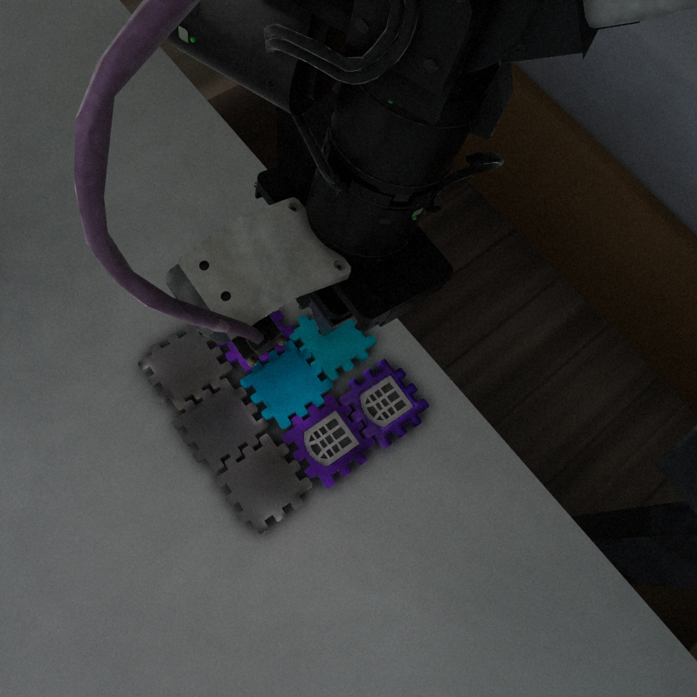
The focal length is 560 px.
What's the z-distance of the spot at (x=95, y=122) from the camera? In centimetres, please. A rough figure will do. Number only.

9

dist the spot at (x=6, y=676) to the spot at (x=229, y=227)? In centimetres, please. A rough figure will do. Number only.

29

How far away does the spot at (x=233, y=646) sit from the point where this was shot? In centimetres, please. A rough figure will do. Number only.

34

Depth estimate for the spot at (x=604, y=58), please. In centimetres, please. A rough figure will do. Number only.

96

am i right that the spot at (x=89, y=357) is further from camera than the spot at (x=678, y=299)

no

